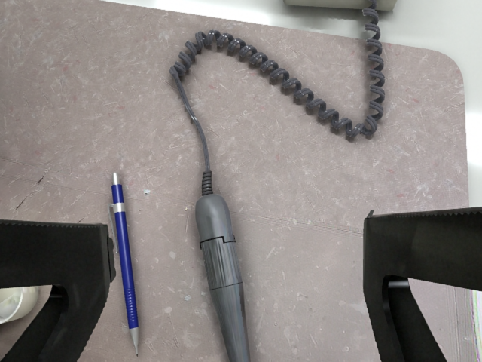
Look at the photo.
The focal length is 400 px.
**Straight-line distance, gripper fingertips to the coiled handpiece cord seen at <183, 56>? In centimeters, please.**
The gap from the gripper tips to the coiled handpiece cord seen at <183, 56> is around 33.3 centimeters.

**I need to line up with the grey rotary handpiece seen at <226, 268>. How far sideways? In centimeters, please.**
Measured left/right from the fingertips, the grey rotary handpiece seen at <226, 268> sits 4.0 centimeters left.

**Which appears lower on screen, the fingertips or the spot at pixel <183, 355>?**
The spot at pixel <183, 355> is lower in the photo.

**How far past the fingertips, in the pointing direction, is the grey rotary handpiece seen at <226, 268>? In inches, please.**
The fingertips would draw even with the grey rotary handpiece seen at <226, 268> after a forward move of 8.7 inches.

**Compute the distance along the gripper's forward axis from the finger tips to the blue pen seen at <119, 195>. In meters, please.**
The forward offset of the blue pen seen at <119, 195> from the gripper's fingertips along the gripper's axis is 0.266 meters.

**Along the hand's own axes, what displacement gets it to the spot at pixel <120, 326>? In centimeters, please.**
Using the gripper's own axes, the move from the fingertips to the spot at pixel <120, 326> is 13.3 centimeters left, 17.0 centimeters down and 22.4 centimeters forward.

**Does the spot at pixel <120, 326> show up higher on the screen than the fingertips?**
No.

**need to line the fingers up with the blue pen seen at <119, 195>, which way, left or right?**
With respect to the fingers, the blue pen seen at <119, 195> is located on the left.

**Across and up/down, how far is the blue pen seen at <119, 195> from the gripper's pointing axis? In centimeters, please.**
The sideways and vertical offset from the gripper's axis to the blue pen seen at <119, 195> is 14.1 centimeters left and 6.6 centimeters down.

